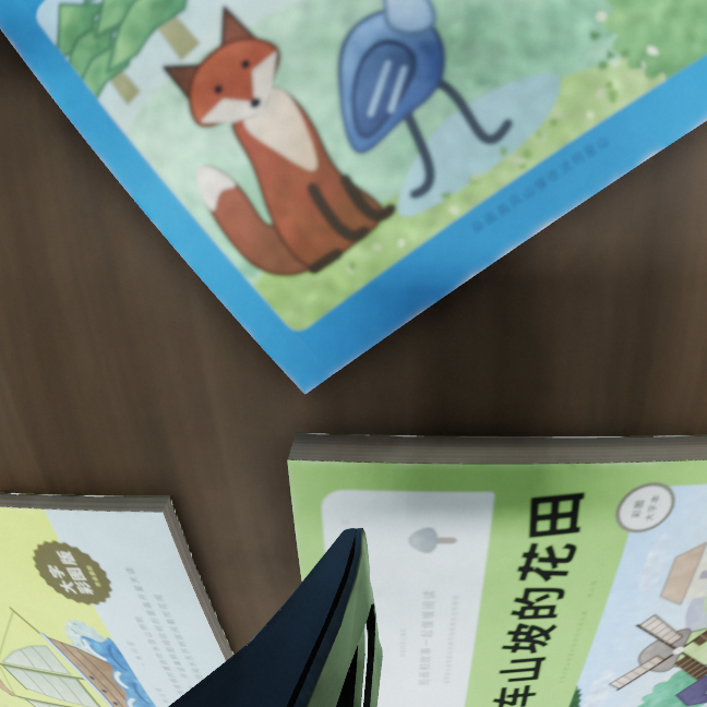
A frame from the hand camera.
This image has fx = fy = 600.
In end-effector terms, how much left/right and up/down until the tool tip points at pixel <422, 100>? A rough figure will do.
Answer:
Left by 2 centimetres and up by 6 centimetres.
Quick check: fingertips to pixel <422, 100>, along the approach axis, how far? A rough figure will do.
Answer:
6 centimetres.
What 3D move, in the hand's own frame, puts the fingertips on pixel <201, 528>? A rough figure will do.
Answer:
Left by 10 centimetres, down by 6 centimetres and forward by 7 centimetres.
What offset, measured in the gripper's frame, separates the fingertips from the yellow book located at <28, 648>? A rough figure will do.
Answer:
Left by 20 centimetres, down by 13 centimetres and forward by 5 centimetres.
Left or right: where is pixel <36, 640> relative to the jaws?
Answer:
Left.
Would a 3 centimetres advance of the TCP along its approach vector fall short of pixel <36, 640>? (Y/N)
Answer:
Y.
